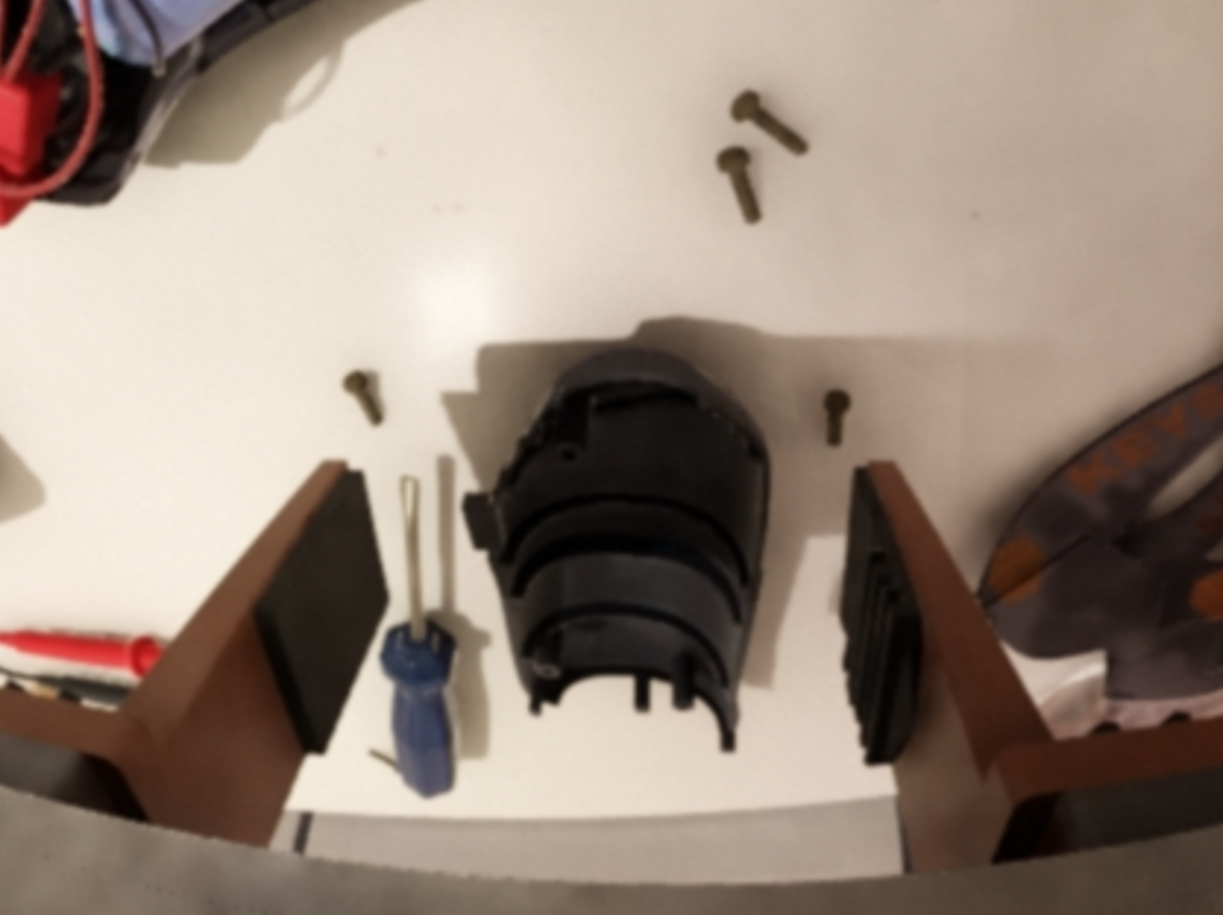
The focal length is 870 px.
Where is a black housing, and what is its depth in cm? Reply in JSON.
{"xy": [643, 544], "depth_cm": 16.7}
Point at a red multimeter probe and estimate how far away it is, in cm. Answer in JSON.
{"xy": [142, 658], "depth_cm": 20.0}
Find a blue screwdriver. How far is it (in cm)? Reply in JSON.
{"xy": [417, 646], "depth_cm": 17.9}
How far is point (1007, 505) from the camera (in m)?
0.164
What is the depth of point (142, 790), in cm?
6.4
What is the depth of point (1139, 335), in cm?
13.5
